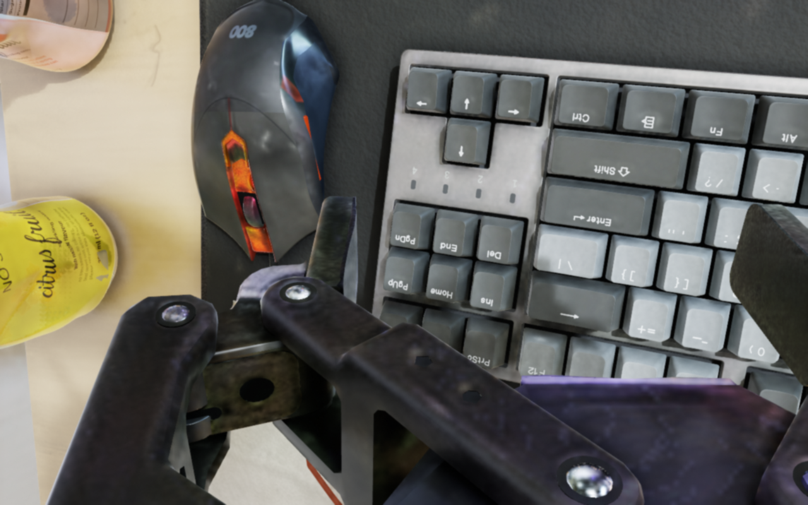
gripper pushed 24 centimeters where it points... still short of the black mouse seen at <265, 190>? no
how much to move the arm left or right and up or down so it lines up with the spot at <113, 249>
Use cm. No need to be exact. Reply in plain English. 19 centimeters left and 12 centimeters down, then it's aligned.
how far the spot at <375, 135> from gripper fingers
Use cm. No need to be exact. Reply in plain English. I'd put it at 17 centimeters.
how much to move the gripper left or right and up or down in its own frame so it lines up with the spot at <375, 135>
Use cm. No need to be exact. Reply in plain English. The alignment correction needed for the spot at <375, 135> in gripper coordinates is 5 centimeters left and 4 centimeters down.
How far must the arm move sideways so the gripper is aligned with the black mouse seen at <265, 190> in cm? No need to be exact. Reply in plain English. Should be 9 centimeters left.
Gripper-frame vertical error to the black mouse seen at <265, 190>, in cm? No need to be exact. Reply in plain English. The up/down offset of the black mouse seen at <265, 190> from the tool axis, in the gripper frame, is 6 centimeters down.
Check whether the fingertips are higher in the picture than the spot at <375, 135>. No.
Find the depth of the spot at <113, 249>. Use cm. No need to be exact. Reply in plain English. The spot at <113, 249> sits about 39 centimeters away.
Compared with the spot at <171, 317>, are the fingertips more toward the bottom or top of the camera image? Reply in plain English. The fingertips are closer to the top edge than the spot at <171, 317>.
